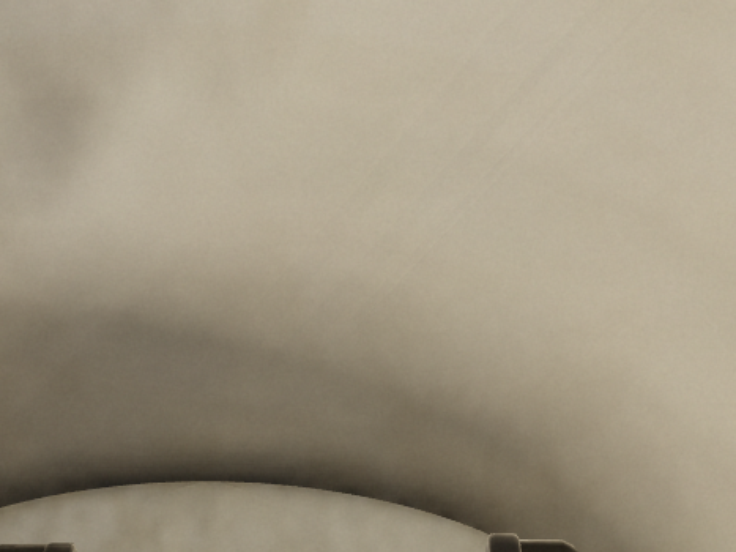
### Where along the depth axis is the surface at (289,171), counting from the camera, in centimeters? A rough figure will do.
I'd estimate 19 cm.

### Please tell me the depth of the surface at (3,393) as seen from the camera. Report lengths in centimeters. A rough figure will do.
About 21 cm from the camera.

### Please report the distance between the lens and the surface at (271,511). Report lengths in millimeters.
Around 219 mm.

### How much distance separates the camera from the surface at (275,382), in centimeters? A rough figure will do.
Maybe 21 cm.

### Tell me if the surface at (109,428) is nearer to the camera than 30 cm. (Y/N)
Y

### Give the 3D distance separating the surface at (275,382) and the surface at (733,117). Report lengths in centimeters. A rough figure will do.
Best guess: 5 cm.

